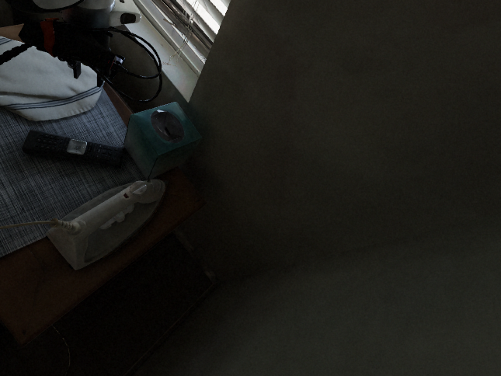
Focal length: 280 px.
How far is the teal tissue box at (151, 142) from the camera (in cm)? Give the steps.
Actual size ≈ 16.7 cm
Edges: (131, 156), (188, 118)
Apparent size = √((188 - 131)² + (156 - 118)²) = 69 px
Depth = focal length · actual size / apparent size = 280 · 16.7 / 69 = 67.8 cm
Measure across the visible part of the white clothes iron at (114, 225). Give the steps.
Actual size ≈ 11.6 cm
Edges: (99, 195), (125, 244)
Apparent size = √((125 - 99)² + (244 - 195)²) = 55 px
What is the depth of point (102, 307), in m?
1.030
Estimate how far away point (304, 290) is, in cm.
56.8
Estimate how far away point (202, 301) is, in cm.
112.8
